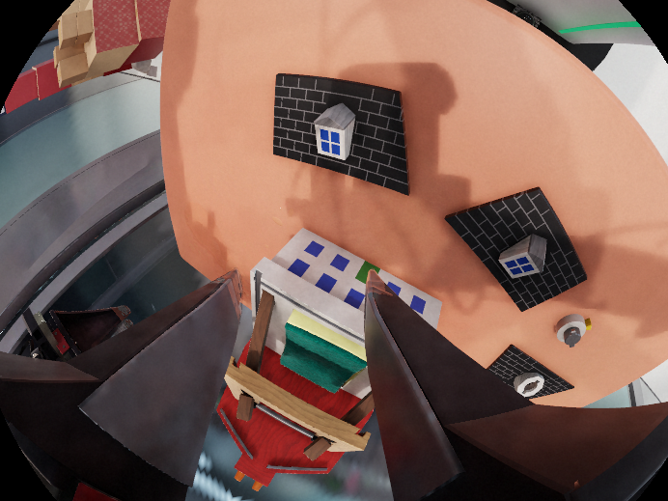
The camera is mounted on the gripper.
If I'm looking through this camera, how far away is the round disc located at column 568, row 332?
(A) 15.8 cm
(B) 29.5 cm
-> A
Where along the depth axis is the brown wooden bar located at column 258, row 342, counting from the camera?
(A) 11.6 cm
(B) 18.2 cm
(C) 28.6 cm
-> B
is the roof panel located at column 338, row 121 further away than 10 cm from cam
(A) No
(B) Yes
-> B
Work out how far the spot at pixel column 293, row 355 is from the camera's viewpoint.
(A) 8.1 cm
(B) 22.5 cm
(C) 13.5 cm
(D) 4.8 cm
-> B
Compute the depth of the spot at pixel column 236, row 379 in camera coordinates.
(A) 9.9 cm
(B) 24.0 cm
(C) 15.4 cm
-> C
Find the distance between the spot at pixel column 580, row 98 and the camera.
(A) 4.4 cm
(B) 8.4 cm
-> B
